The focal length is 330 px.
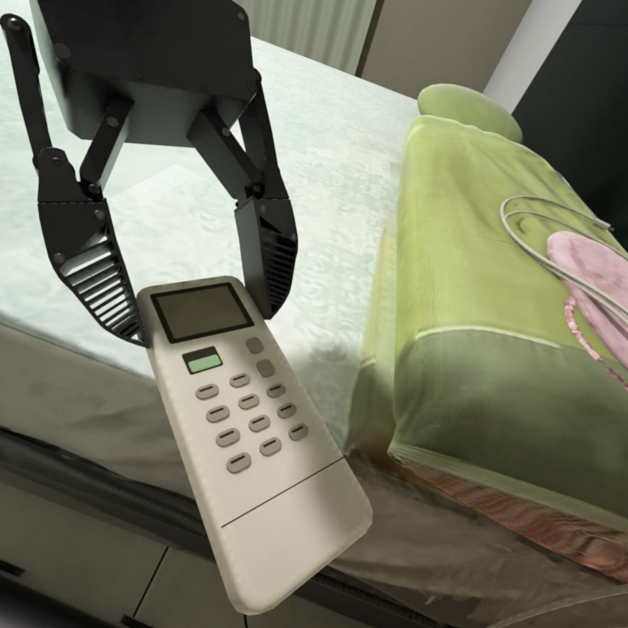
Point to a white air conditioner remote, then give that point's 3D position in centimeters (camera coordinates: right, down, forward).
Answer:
(266, 420), at (-2.0, 4.4, 13.4)

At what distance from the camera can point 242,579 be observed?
99 mm

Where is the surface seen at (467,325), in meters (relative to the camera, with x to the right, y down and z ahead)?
(0.111, 0.008, 0.236)

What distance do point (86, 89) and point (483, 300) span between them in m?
0.265

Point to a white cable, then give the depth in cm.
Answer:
(624, 308), 24.0 cm

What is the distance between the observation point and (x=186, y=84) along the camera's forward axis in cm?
13.4

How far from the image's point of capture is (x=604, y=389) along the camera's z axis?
0.209 m

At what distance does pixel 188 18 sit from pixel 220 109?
3.3cm

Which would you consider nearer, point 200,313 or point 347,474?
point 347,474

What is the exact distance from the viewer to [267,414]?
0.451ft

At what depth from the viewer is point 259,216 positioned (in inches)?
6.54

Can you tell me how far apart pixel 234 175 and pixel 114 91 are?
5.7 centimetres

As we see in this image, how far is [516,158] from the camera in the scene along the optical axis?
0.642 m

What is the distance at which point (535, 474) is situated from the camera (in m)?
0.183

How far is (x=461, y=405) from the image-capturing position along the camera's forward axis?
20.3cm

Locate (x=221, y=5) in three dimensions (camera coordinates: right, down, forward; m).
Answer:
(-0.040, -0.135, 0.143)

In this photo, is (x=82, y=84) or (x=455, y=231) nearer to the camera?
(x=82, y=84)

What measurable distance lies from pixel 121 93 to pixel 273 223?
0.079 m
